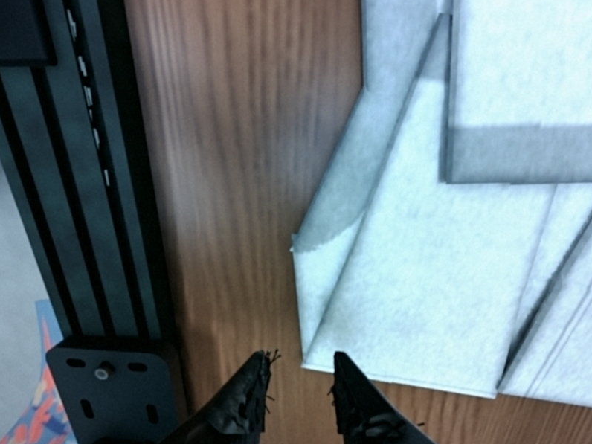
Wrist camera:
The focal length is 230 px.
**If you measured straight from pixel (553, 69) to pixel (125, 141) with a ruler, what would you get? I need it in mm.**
172 millimetres

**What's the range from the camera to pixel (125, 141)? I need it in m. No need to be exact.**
0.10 metres

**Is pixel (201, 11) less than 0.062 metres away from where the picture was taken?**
nope

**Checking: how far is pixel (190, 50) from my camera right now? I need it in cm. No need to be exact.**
11 centimetres

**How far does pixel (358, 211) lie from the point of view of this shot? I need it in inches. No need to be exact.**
5 inches

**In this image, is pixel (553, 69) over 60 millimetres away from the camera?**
yep

